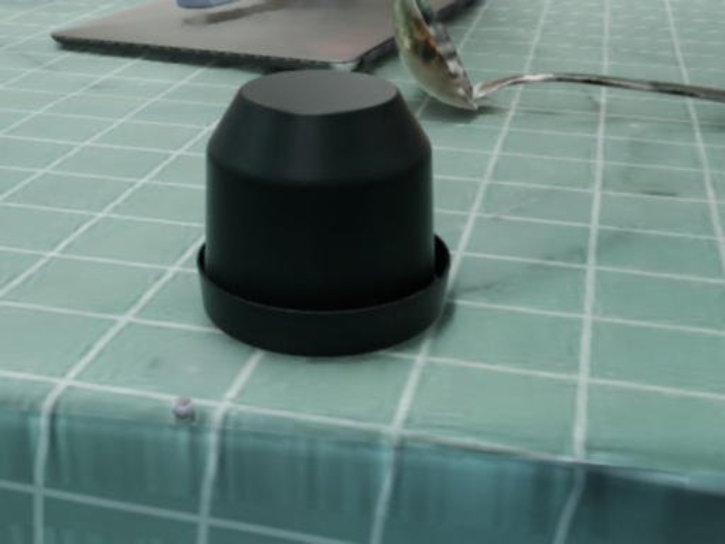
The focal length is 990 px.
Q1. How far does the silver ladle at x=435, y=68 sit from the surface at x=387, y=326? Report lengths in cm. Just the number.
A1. 23.0

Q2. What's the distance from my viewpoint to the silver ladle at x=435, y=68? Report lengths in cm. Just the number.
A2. 49.2

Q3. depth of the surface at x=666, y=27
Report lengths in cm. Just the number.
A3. 72.4

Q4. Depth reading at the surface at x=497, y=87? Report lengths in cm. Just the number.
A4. 51.7

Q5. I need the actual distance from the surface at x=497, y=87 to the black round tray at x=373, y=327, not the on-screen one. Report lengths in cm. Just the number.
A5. 25.9

